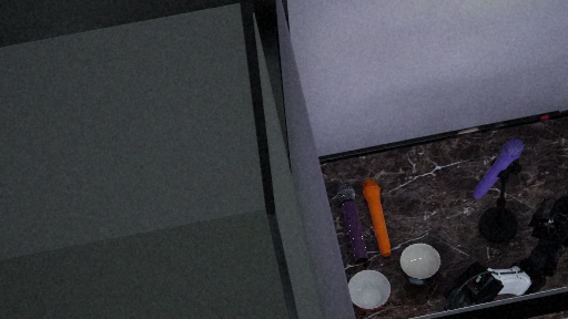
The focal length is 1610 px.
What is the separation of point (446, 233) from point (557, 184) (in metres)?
0.354

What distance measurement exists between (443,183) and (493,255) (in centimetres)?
26.7

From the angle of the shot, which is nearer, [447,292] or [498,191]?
[447,292]

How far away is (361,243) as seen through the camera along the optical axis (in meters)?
4.458

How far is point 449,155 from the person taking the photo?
15.198ft

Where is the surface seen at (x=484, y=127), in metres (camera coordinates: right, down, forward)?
(0.584, -0.092, 4.702)

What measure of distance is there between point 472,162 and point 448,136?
12.7 cm

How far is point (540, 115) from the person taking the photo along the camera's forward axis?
4.714 m

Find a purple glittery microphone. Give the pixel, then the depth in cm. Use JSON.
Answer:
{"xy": [361, 256], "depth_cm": 443.7}

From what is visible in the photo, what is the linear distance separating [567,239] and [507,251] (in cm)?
29.3

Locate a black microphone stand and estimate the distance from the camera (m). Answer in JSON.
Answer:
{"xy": [495, 220], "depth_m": 4.490}

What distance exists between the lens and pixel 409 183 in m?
4.592

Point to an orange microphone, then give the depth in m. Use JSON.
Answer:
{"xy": [375, 204], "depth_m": 4.516}

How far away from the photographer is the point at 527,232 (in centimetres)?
449.0

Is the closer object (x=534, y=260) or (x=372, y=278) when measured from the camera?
(x=534, y=260)

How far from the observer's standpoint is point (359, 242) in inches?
175.54

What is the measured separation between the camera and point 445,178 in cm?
459.3

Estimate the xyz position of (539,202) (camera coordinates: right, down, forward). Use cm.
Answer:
(72.0, 12.0, 453.8)

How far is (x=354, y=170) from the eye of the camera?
4.624 meters
